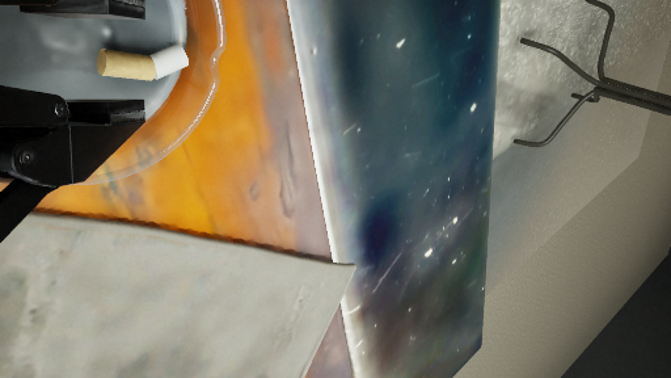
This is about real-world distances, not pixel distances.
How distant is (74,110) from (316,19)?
463mm

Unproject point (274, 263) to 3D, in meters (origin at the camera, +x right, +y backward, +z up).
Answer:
(-0.039, -0.331, -0.047)

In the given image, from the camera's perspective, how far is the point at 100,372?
28.0 centimetres

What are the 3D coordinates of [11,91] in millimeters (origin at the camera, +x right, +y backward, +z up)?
(-63, -101, 19)

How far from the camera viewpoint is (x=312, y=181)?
1.095ft

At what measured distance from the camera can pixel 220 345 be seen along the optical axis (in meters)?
0.33

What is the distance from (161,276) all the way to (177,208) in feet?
0.13

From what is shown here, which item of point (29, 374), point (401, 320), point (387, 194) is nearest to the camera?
point (29, 374)

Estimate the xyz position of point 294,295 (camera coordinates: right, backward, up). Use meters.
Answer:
(-0.028, -0.360, -0.074)

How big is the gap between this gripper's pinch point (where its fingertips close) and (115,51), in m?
0.06

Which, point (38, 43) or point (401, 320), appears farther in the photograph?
point (401, 320)

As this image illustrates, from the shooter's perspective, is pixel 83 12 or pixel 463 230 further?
pixel 463 230

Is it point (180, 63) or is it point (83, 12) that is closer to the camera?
point (83, 12)

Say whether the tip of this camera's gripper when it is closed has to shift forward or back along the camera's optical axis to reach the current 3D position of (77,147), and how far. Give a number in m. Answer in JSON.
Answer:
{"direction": "back", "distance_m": 0.037}

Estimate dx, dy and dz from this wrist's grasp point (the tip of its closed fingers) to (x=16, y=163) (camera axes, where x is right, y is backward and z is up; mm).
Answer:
(8, 57, -34)

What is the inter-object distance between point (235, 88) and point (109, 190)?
79 mm

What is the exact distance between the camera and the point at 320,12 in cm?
57.4

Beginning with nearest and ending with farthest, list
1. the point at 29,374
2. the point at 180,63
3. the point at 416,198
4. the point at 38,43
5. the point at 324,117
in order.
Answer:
the point at 38,43 < the point at 180,63 < the point at 29,374 < the point at 324,117 < the point at 416,198

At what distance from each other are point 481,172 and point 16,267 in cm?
85.0

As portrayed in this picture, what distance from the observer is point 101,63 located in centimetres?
20.9

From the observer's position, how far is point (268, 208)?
318 millimetres

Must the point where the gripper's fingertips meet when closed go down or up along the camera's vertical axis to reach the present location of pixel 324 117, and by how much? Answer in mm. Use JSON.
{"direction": "up", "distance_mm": 49}

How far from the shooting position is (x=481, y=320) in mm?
1263

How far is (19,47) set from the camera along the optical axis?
192mm

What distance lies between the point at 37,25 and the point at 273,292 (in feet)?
0.69

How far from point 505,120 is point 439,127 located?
120.6cm

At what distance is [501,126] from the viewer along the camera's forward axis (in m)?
1.92
